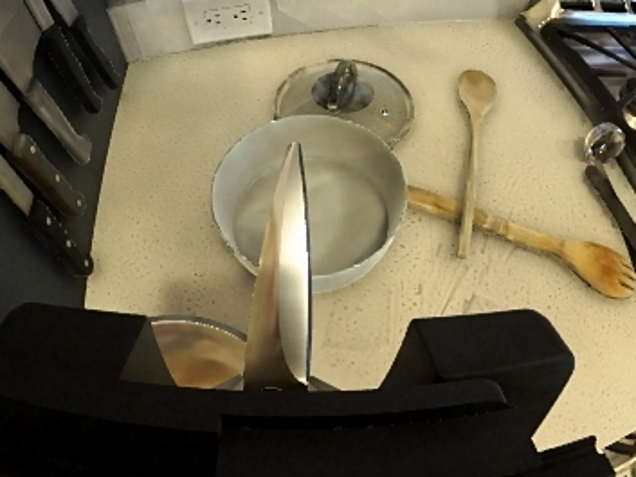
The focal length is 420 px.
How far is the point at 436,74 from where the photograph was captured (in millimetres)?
540

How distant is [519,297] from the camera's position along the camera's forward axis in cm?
38.3

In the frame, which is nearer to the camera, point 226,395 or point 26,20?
point 226,395

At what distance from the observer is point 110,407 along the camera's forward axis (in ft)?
0.110

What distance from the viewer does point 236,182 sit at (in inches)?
16.50

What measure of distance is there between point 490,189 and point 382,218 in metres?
0.135

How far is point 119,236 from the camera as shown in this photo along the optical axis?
0.425m

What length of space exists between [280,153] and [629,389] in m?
0.447

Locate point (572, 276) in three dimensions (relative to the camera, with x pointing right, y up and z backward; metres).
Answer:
(0.267, -0.048, -0.391)

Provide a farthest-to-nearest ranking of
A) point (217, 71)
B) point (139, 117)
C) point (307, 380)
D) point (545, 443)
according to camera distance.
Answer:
point (217, 71) > point (139, 117) > point (545, 443) > point (307, 380)

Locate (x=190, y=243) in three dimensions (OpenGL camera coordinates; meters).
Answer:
(-0.131, -0.007, -0.420)

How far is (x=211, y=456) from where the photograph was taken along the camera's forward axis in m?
0.039

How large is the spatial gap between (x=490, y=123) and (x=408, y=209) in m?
0.180

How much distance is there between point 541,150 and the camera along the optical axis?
47.1 cm

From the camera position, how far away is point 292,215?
152 mm

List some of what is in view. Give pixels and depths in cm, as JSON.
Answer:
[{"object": "kitchen knife", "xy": [67, 9], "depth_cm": 34.4}]

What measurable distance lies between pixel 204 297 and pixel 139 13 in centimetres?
42.1

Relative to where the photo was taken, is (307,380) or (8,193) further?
(8,193)
